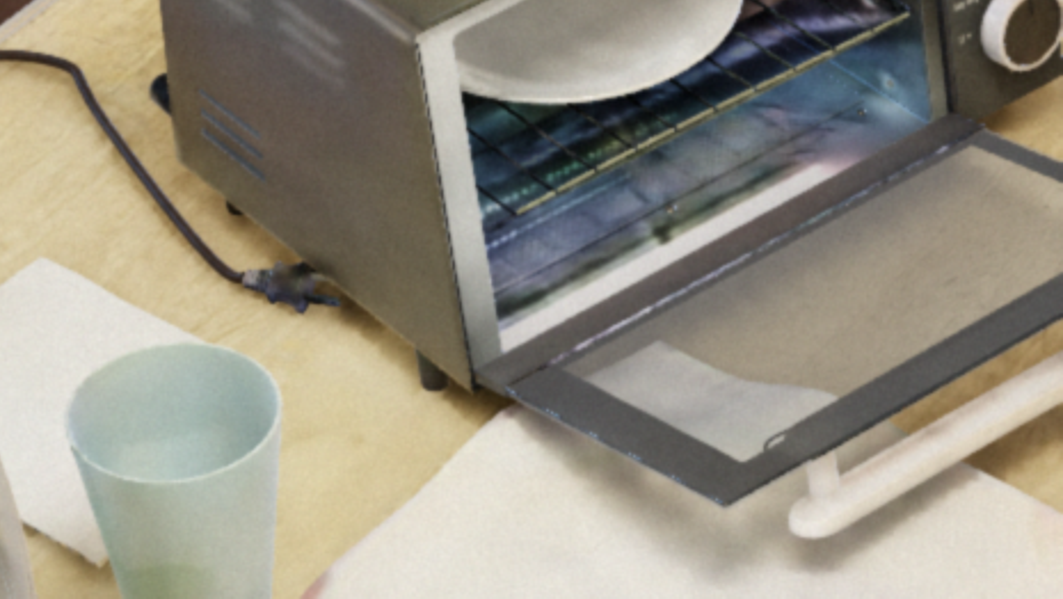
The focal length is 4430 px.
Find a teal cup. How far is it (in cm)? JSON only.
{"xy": [209, 408], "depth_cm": 185.5}
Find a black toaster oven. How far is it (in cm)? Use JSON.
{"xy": [826, 277], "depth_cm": 197.5}
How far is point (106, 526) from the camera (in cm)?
181.3
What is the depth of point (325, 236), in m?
2.019
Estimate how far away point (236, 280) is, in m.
2.069
